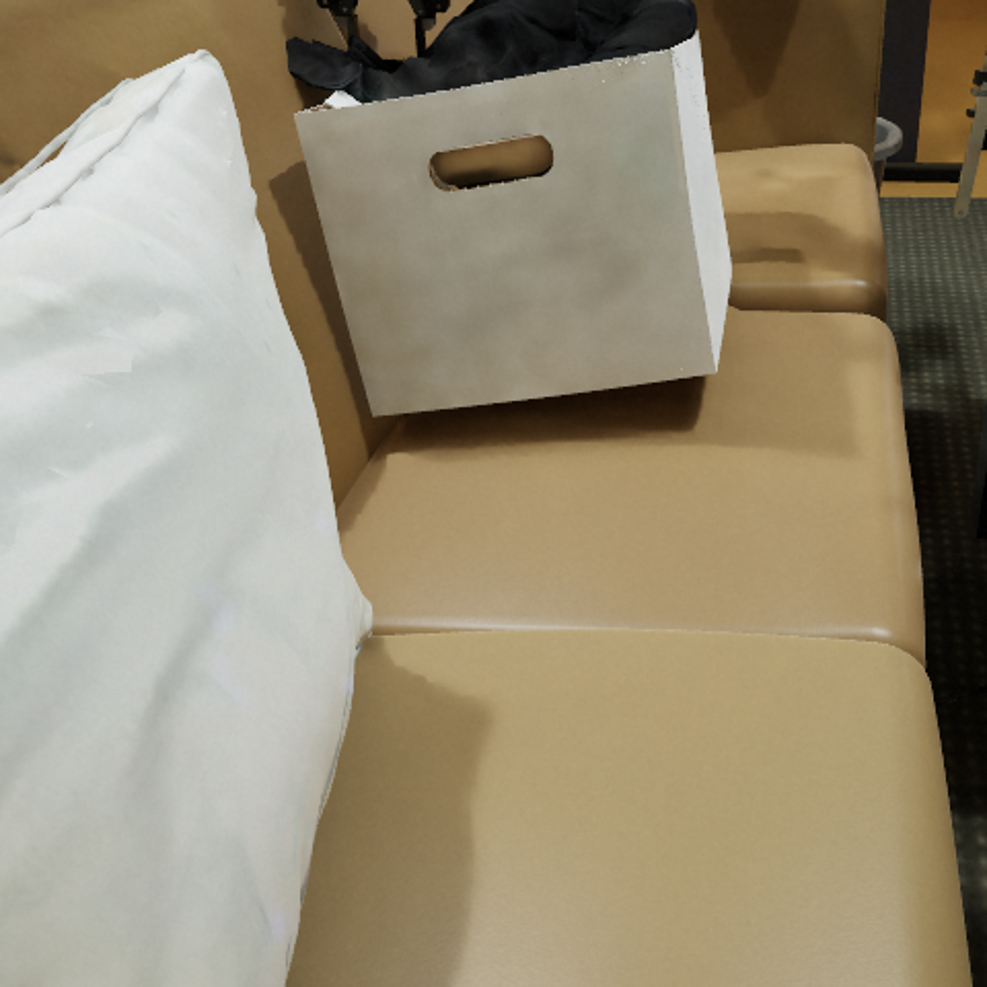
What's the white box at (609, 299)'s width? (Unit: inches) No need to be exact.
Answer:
14
